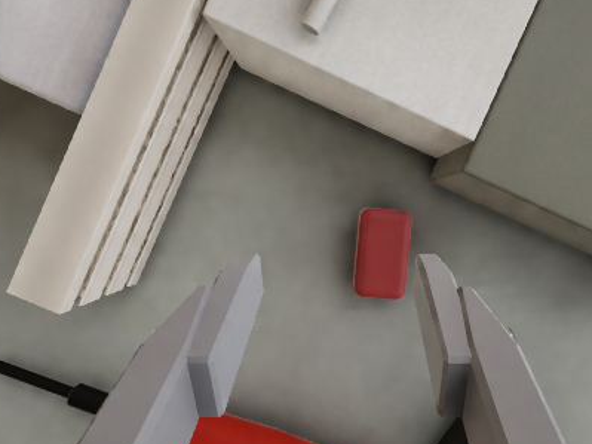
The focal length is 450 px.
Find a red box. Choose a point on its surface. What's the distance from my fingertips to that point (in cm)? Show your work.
Where the fingertips would meet: at (337, 273), depth ≈ 14.4 cm
Red box: at (387, 242), depth ≈ 22.3 cm
Forward = object depth - fingertip depth = 22.3 - 14.4 = 7.9 cm
Right of the fingertips ≈ 2.1 cm
Down from the fingertips ≈ -0.7 cm
Total distance = √(forward² + right² + down²) = √(7.9² + 2.1² + (-0.7)²) = 8.2 cm
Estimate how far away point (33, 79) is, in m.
0.185
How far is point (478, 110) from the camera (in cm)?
18.1
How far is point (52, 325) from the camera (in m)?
0.248
